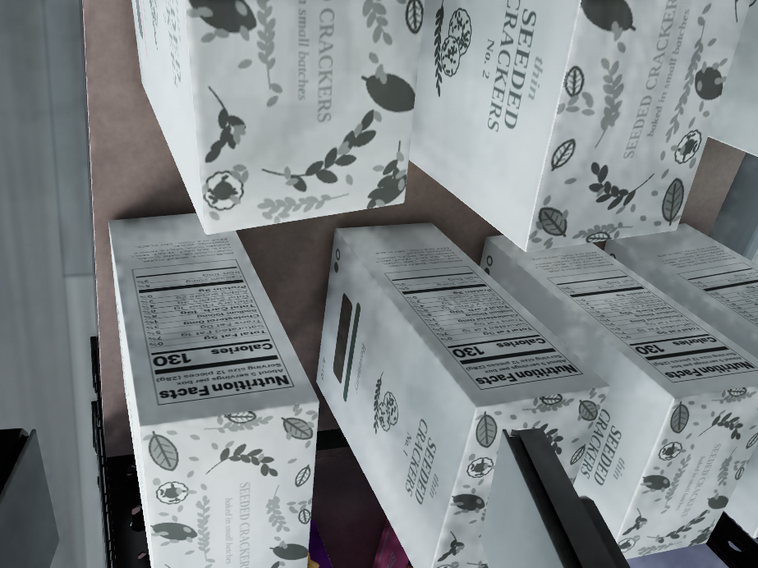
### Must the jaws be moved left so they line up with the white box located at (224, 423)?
Yes

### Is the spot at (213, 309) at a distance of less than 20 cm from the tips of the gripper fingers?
Yes

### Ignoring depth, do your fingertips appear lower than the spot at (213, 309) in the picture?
Yes

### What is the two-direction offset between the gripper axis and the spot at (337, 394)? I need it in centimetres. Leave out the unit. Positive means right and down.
4.0, 17.0

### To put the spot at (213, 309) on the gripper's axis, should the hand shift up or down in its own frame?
down

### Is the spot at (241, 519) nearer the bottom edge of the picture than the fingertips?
Yes

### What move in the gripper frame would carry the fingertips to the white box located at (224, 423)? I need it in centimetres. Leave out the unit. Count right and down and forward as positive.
-1.8, 6.1, 8.1

